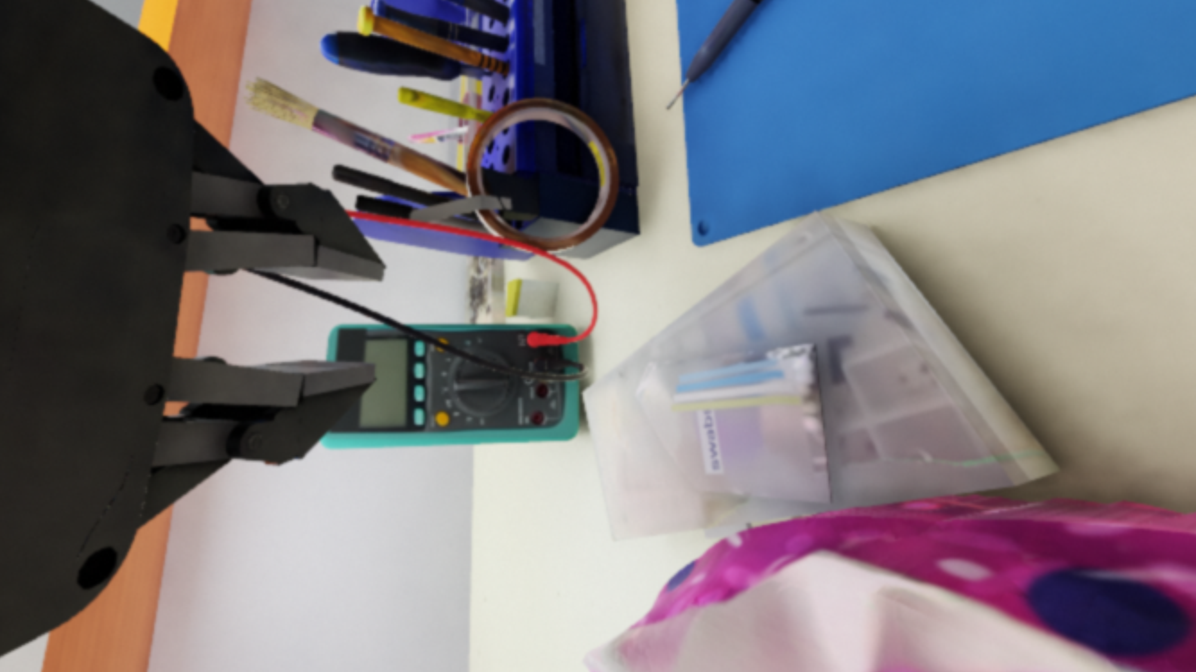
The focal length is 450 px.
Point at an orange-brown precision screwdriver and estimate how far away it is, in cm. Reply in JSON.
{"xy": [372, 22], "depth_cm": 23.7}
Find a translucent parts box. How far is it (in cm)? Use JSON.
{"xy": [822, 284], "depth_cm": 15.4}
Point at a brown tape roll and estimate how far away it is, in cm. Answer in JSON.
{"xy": [520, 110], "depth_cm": 25.6}
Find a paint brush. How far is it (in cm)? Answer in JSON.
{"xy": [377, 147], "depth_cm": 25.7}
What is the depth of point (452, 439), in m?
0.32
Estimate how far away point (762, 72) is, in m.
0.22
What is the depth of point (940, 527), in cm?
10.5
